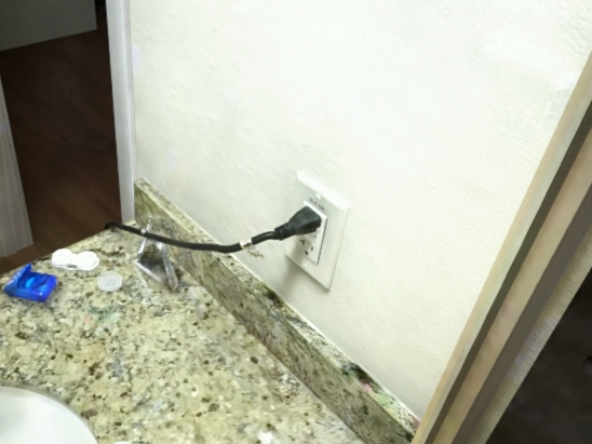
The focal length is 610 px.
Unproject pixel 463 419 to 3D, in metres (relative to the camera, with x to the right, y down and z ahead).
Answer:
(0.121, 0.143, 0.451)

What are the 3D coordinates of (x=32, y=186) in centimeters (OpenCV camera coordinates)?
(-99.7, -13.5, 225.0)

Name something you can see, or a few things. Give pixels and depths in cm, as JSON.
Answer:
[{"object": "packet", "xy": [156, 236], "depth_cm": 74.9}, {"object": "blue floss container", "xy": [23, 286], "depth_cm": 77.6}]

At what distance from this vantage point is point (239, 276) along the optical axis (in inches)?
29.79

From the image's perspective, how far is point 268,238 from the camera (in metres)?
0.594

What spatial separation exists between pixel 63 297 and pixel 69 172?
1.685m

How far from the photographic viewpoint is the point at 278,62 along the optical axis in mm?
583

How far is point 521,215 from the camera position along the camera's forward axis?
337 mm

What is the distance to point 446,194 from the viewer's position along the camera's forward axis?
0.499 metres

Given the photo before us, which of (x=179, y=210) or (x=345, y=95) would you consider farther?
(x=179, y=210)

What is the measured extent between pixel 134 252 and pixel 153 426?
11.22 inches

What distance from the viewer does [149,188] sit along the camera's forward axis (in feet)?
2.851

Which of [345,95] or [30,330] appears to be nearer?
[345,95]

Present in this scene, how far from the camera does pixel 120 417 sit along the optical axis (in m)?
0.670

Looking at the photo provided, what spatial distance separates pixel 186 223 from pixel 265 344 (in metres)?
0.195

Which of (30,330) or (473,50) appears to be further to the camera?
(30,330)

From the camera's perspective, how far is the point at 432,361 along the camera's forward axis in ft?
1.924

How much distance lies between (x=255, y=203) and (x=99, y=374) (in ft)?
0.898
